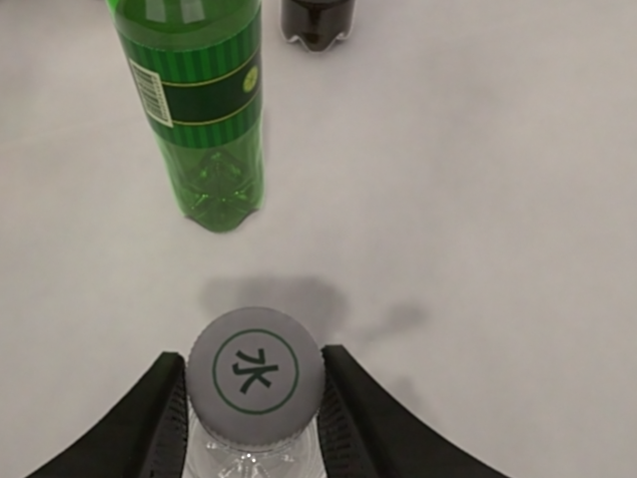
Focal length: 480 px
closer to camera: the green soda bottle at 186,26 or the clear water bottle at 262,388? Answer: The clear water bottle.
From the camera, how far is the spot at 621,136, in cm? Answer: 38.2 cm.
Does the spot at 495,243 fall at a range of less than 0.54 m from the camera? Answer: Yes.
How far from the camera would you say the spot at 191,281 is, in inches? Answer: 11.8 in.
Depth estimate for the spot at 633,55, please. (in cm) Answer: 42.2 cm.
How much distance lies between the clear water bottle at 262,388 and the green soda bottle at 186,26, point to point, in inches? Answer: 5.2 in.
